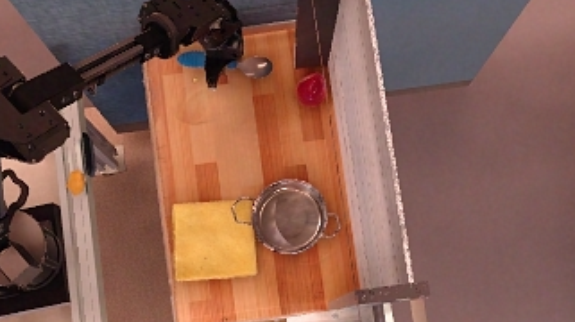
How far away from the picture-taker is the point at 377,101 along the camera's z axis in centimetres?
69.7

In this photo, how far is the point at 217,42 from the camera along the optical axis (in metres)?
0.946

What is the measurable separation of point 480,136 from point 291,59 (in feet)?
2.105

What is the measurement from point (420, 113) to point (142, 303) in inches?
26.56

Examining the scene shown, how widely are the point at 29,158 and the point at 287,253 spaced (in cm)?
40.1

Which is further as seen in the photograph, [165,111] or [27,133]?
[165,111]

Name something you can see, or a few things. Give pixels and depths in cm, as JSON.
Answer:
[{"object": "yellow cloth", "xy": [196, 256], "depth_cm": 102.5}, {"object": "silver metal pot", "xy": [282, 208], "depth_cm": 104.5}]

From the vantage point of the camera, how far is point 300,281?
1027 mm

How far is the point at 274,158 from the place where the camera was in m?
1.061

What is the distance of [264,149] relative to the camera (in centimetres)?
106.3

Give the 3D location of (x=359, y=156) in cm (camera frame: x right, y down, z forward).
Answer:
(7.8, -0.4, 87.0)

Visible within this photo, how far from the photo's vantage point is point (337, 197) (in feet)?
3.447

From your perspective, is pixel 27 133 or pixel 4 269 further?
pixel 4 269

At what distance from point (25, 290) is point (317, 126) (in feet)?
1.485

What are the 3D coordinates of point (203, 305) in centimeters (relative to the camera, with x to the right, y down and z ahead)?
(-11.2, 19.1, 102.0)

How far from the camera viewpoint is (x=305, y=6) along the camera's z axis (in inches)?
33.94

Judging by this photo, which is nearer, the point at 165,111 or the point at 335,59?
the point at 335,59

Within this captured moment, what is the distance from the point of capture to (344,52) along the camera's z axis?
34.85 inches
